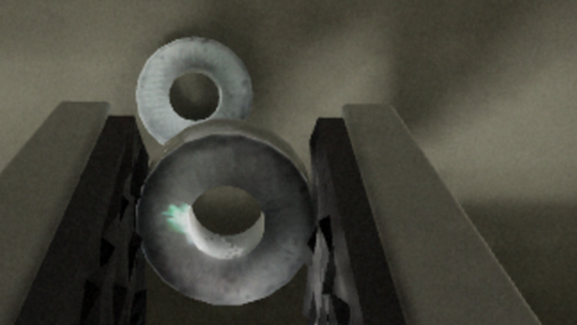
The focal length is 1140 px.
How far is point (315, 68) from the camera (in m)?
0.13
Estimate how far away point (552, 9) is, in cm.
13.6
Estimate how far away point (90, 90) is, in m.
0.13
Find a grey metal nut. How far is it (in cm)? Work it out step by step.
Location: (195, 170)
Edge pixels: (199, 299), (255, 123)
Size in the image = sqrt((255 - 199)**2 + (299 - 123)**2) = 185 px
True size ~ 1.4 cm
Depth = focal length * true size / size in the image = 1140 * 1.4 / 185 = 8.6 cm
